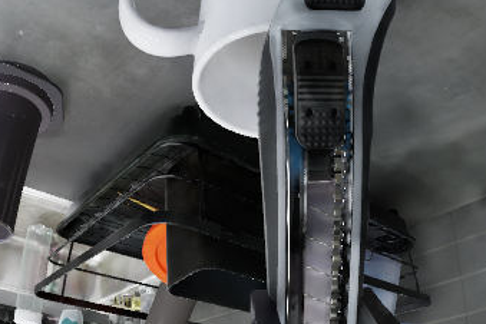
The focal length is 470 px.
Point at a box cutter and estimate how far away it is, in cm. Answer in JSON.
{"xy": [324, 125], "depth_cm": 13.5}
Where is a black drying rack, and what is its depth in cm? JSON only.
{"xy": [187, 222], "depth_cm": 32.4}
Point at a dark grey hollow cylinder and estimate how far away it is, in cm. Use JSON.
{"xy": [25, 112], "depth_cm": 34.2}
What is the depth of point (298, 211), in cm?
14.4
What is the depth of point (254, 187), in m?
0.411
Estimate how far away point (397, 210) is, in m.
0.590
